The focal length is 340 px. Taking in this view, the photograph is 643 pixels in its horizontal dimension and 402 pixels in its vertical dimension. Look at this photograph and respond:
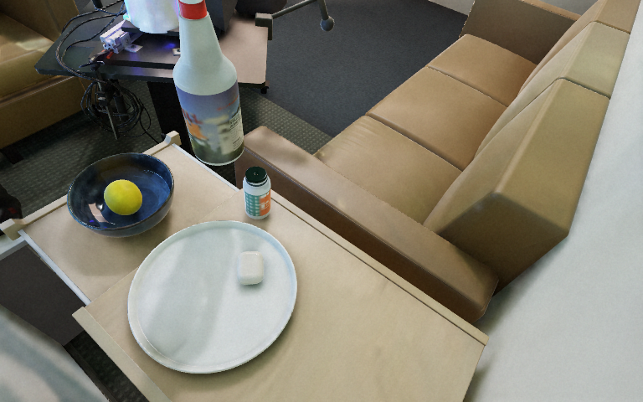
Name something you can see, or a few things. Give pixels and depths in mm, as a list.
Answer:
- white earbud case [249,274]: 569 mm
- white plate [207,319]: 535 mm
- yellow lemon [130,198]: 644 mm

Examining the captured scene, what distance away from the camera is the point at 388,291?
1.999 ft

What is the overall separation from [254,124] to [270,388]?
1.711m

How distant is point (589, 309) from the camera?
0.393m

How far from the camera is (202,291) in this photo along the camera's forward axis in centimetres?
56.4

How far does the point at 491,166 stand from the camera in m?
0.768

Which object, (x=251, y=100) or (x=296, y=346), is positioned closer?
(x=296, y=346)

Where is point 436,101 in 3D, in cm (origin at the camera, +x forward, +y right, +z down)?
(152.0, 51.3, -44.2)

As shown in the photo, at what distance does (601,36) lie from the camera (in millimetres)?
1192

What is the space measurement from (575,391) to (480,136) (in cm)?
127.5

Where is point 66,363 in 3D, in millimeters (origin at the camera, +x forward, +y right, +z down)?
(911, -680, 432)

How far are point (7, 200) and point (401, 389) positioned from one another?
89.0 centimetres

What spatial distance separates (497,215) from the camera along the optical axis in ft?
2.106

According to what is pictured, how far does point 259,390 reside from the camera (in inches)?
19.19

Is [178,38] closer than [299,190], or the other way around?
[299,190]

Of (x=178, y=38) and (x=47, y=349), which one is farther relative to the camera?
(x=178, y=38)

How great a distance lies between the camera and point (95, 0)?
3.652 ft

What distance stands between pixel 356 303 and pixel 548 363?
0.916 ft
